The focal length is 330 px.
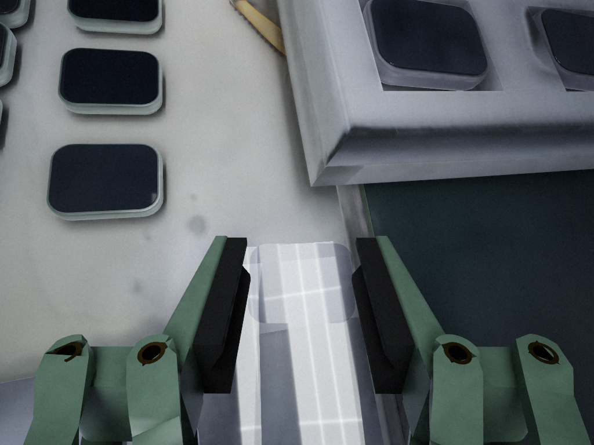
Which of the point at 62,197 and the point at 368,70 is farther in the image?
the point at 62,197

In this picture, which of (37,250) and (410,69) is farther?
(37,250)

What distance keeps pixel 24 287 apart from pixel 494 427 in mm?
179

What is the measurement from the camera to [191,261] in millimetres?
160

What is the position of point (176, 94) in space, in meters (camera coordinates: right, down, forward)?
(-0.069, -0.073, 0.188)

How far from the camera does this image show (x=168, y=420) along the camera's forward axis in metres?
0.063

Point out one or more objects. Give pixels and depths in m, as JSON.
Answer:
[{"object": "yellow knife", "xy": [253, 15], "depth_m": 0.211}, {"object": "clear rounded square", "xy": [285, 295], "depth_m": 0.136}]

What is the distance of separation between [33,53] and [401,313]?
0.225 metres

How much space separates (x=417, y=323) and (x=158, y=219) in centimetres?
12.9

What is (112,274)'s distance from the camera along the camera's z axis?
0.152 metres

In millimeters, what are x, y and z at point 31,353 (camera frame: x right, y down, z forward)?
(-109, 54, 136)

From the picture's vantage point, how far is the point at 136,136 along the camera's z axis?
0.175m

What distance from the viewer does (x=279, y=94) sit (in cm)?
20.3

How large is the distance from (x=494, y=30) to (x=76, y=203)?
0.190 meters

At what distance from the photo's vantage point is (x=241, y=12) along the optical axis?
0.213m

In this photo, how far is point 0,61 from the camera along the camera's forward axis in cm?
16.0

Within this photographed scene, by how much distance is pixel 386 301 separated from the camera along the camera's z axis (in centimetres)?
9.7

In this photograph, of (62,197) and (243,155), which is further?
(243,155)
